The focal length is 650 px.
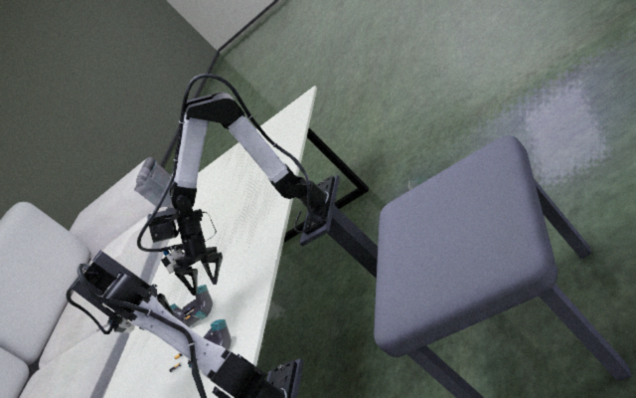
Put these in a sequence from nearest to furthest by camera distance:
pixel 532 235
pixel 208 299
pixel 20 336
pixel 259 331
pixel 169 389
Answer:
pixel 532 235, pixel 259 331, pixel 169 389, pixel 208 299, pixel 20 336

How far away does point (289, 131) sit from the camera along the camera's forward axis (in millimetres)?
2369

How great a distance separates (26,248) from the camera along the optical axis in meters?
3.124

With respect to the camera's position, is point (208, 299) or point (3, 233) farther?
point (3, 233)

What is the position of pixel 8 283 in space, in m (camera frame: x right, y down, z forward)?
(-1.408, 0.382, 2.954)

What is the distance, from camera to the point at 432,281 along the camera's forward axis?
1312mm

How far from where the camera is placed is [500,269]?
1.206 metres

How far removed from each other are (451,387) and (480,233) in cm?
37.1

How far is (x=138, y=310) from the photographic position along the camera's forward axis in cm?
121.7

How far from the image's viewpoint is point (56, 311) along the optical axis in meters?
3.077

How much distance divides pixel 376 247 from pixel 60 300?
1.928 m

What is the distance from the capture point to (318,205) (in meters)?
1.730

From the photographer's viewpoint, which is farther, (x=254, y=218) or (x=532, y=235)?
(x=254, y=218)

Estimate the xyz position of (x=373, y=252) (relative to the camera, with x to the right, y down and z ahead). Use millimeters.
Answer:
(155, 149, 1826)

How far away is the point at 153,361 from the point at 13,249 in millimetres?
1539

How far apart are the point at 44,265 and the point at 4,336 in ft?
1.429

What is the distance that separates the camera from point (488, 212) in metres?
1.331

